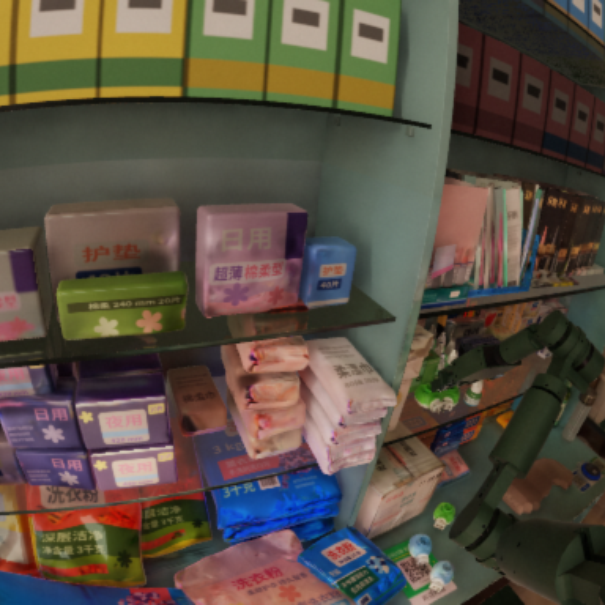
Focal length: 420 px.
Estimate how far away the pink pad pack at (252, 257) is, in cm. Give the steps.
True size ≈ 15.6 cm
Opposite edges: (252, 203), (252, 311)
Size in the image = 311 - 203 = 108 px
Depth = focal length * true size / size in the image = 420 * 15.6 / 108 = 60.7 cm
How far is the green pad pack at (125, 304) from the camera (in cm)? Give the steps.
True size ≈ 16.7 cm
Opposite edges: (58, 310), (187, 300)
Size in the image = sqrt((187 - 58)^2 + (310 - 300)^2) = 129 px
Depth = focal length * true size / size in the image = 420 * 16.7 / 129 = 54.4 cm
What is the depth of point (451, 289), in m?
0.666
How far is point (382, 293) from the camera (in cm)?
66.1
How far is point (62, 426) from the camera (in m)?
0.554
